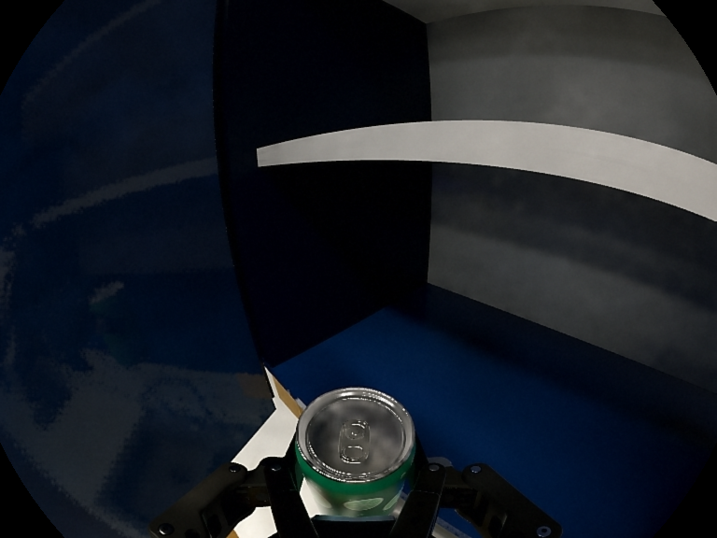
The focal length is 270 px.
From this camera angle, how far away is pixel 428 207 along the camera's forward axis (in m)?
0.457

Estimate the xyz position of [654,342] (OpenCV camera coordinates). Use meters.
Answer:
(0.421, 0.104, 0.214)

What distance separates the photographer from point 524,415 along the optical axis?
22.4cm

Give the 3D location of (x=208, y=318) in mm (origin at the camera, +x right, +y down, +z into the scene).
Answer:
(-139, 46, 227)

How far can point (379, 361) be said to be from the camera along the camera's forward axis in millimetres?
327

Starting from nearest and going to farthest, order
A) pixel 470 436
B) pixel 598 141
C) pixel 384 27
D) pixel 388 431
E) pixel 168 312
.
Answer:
pixel 598 141 < pixel 388 431 < pixel 168 312 < pixel 470 436 < pixel 384 27

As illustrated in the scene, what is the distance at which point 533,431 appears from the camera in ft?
0.668

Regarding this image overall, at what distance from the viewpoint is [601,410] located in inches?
7.73

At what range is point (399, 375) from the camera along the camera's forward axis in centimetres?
30.4

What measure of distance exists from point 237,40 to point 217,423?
388 mm

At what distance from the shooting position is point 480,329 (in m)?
0.372

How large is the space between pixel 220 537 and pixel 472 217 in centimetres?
46.2

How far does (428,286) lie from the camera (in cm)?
50.6

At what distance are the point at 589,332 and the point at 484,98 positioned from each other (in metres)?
0.382

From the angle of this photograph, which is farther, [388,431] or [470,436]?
[470,436]

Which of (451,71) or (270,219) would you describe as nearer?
(270,219)

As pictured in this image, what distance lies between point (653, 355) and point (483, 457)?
320 mm

